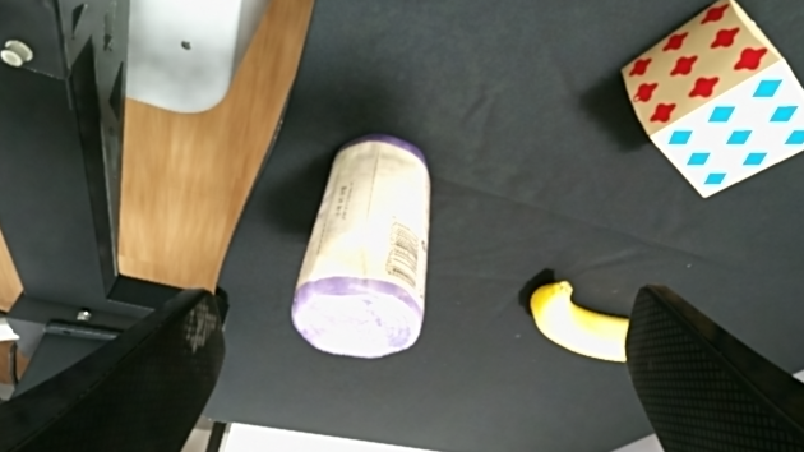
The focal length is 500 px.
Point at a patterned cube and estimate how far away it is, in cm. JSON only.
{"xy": [737, 100], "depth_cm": 21.0}
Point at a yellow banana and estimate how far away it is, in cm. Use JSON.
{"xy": [596, 328], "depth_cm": 42.7}
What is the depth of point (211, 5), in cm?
35.9
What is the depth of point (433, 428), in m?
0.689
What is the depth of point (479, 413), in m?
0.642
